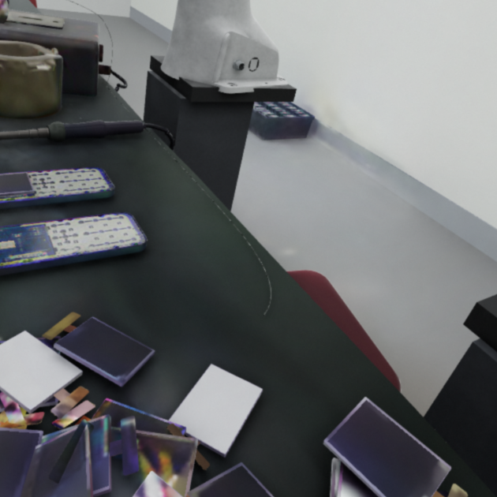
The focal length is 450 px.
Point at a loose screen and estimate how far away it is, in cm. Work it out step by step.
Position in the image: (12, 374)
Edges: (11, 399), (52, 348)
Span in the image = sqrt((52 - 11)^2 + (399 - 348)^2) = 65 px
Real span: about 3.6 cm
Depth = focal length * real span / span in the image = 450 * 3.6 / 65 = 24.9 cm
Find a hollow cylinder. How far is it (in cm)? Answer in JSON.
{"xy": [1, 77], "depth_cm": 48.9}
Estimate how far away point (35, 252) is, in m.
0.314
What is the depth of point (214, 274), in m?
0.343
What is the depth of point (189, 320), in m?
0.298
